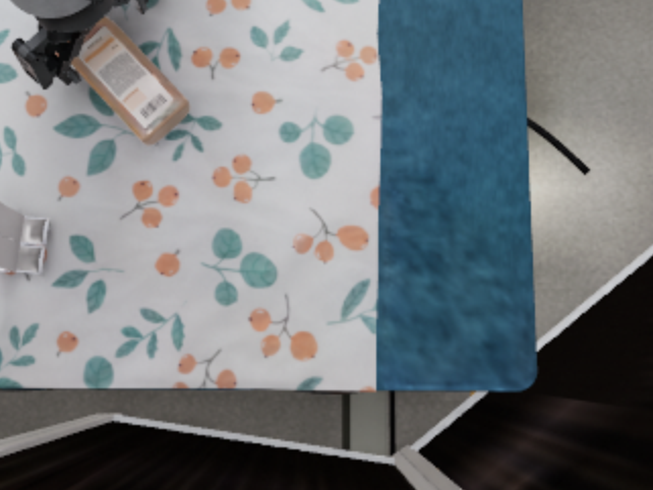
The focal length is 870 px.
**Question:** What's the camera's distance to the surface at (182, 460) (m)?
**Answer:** 1.137 metres

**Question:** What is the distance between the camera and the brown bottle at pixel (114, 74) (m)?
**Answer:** 0.855 metres

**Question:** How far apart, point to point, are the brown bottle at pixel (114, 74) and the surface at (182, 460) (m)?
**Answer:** 0.534 metres

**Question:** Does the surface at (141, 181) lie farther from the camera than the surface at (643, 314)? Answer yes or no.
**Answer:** no

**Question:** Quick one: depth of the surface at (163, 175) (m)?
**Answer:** 0.883 metres

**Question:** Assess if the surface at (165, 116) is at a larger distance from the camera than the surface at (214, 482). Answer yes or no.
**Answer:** no

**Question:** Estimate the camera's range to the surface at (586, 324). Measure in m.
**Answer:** 1.431 metres

